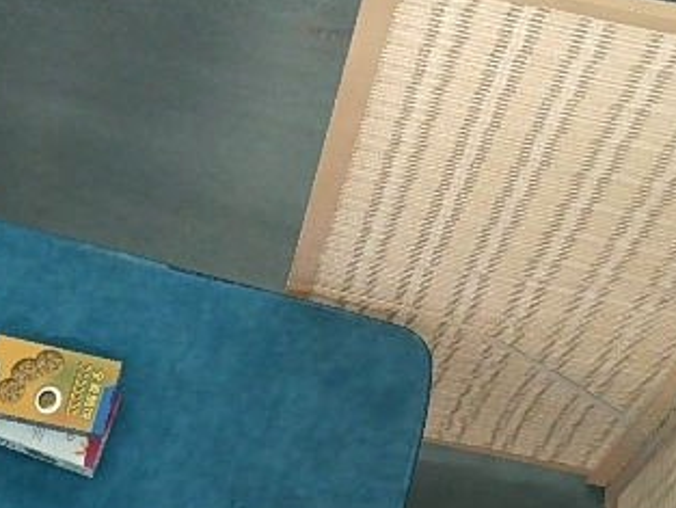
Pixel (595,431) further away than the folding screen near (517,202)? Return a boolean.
True
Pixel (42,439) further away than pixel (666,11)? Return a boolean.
True
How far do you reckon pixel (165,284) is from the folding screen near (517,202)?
My estimate is 0.56m.
